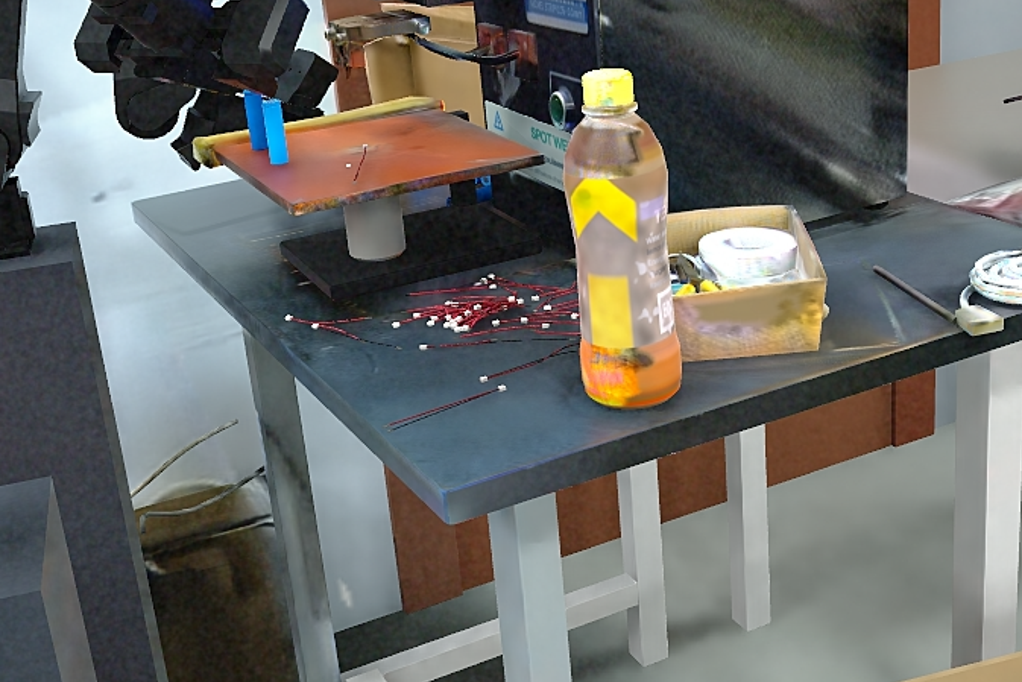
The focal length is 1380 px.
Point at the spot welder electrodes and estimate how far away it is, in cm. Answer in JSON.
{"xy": [339, 32], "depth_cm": 109.7}
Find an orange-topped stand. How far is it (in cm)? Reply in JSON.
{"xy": [432, 243], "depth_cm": 119.0}
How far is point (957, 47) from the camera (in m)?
2.236
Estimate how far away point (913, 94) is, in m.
1.783
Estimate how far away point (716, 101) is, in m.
1.105
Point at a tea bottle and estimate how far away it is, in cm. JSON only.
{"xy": [629, 354], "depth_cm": 86.0}
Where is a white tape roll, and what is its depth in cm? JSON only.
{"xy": [755, 245], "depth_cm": 106.5}
